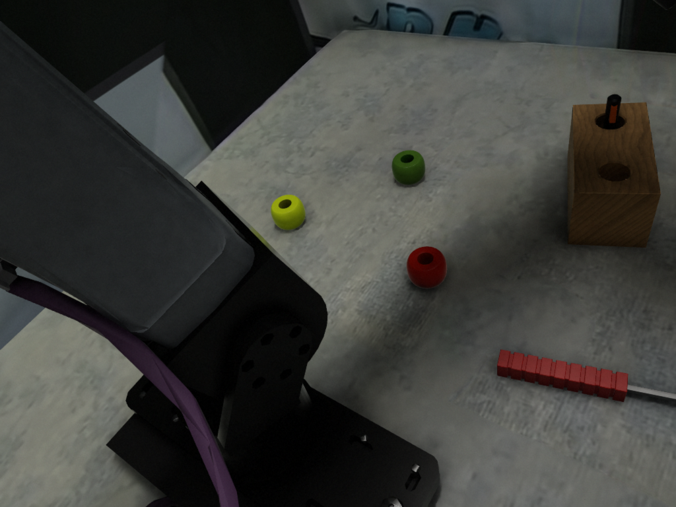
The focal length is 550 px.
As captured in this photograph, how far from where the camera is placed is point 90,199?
167 millimetres

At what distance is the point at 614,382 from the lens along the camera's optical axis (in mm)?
309

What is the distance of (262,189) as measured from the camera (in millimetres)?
517

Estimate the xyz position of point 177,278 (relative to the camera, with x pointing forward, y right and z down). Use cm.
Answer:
(19.3, -5.6, 0.9)

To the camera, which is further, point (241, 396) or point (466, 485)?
point (466, 485)

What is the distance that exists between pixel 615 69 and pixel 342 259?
33.0 centimetres

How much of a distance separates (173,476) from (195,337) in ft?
0.525

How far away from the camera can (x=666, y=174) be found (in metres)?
0.421

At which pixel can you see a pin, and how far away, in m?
(612, 118), 0.390 m

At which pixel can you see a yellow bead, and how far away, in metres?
[282,215], 0.457 metres

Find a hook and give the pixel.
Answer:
[543,373]

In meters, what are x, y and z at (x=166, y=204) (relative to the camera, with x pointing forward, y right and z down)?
(0.181, -0.056, -0.016)

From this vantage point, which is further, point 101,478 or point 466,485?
point 101,478

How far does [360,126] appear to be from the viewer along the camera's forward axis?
55.2 centimetres

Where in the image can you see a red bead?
[430, 269]

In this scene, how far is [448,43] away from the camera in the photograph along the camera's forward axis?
624 millimetres

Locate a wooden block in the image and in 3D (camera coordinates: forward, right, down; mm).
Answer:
(612, 174), at (379, 189, -54)

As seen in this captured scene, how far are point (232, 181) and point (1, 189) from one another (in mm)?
389

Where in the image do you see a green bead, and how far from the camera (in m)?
[410, 166], 0.462 m

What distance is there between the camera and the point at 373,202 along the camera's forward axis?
1.543 ft

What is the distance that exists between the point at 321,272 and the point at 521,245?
0.151m

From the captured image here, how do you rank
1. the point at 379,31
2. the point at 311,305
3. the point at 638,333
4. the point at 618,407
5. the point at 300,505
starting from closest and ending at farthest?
the point at 311,305
the point at 300,505
the point at 618,407
the point at 638,333
the point at 379,31

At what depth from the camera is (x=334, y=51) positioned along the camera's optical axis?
670 mm
